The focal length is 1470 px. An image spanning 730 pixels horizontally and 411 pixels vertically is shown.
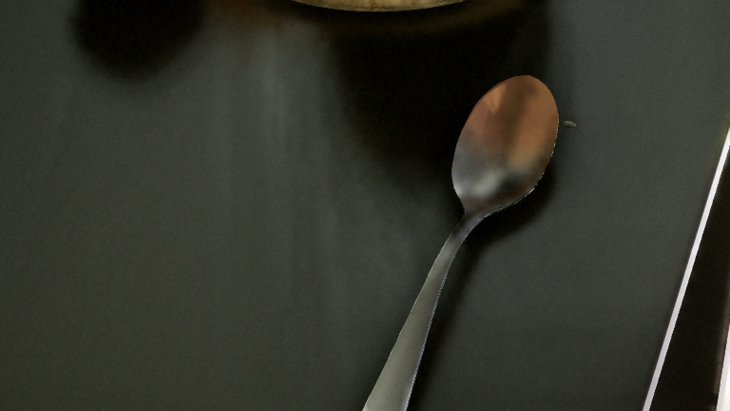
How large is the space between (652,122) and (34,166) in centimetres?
22.1

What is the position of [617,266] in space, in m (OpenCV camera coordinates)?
(0.081, 0.020, 0.476)

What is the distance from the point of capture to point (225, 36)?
574 millimetres

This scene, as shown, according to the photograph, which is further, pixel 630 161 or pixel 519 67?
pixel 519 67

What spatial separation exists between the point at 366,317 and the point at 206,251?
63mm

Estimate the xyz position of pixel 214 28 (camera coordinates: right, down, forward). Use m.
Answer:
(-0.059, -0.070, 0.578)

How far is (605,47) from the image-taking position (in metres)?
0.552

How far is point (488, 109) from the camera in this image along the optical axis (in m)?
0.516

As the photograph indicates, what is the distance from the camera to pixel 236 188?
51.5cm

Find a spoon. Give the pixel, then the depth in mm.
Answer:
[505, 133], 514 mm

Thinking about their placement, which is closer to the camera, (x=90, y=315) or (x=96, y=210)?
(x=90, y=315)

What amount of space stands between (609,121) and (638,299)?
8.3 cm

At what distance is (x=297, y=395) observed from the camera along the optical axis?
45.0 centimetres

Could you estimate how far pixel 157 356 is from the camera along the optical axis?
0.465 metres

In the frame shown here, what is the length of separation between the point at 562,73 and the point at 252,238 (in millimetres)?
134

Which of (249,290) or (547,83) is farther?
(547,83)

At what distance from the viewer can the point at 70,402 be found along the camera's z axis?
1.492 feet

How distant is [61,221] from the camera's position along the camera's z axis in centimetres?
51.0
